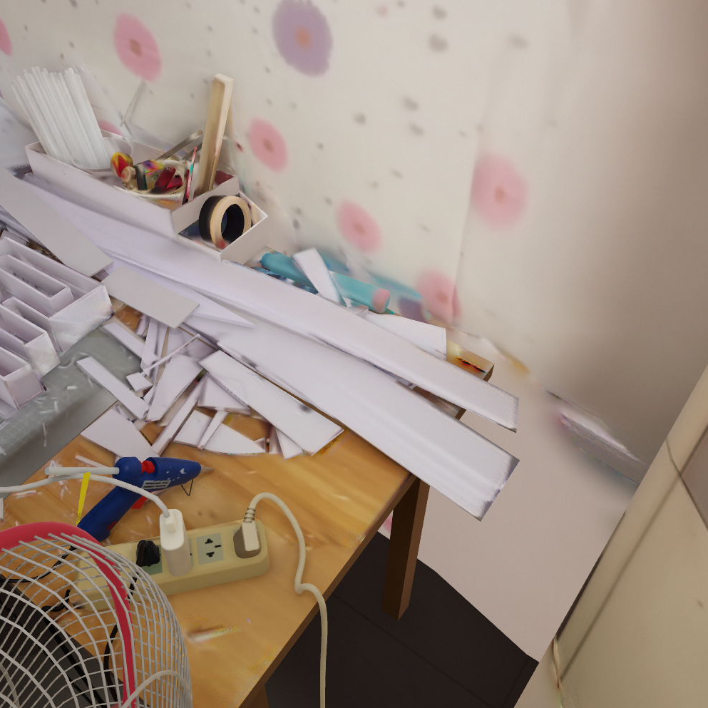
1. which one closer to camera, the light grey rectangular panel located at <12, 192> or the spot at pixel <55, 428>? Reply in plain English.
Looks like the spot at pixel <55, 428>.
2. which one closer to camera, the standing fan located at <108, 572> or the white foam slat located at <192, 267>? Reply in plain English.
Looks like the standing fan.
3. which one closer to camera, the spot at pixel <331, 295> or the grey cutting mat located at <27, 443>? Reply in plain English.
Looks like the grey cutting mat located at <27, 443>.
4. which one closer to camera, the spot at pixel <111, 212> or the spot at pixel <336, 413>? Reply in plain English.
Looks like the spot at pixel <336, 413>.
